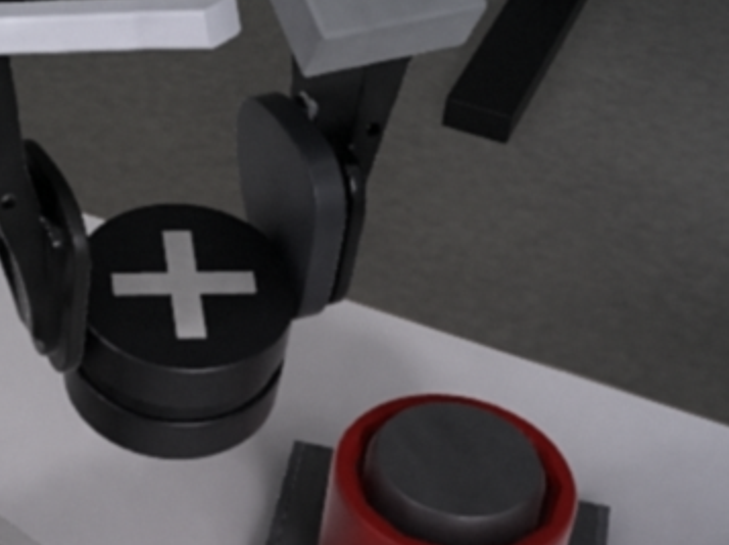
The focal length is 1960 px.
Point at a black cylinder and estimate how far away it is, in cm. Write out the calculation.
Position in the image: (176, 364)
Endpoints: (158, 458), (203, 206)
Size in the image = sqrt((203 - 158)^2 + (458 - 206)^2) = 256 px
Real size ≈ 5.5 cm
Depth = focal length * real size / size in the image = 1960 * 5.5 / 256 = 42.1 cm
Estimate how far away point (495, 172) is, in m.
1.96
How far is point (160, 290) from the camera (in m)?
0.41
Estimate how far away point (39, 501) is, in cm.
54.6
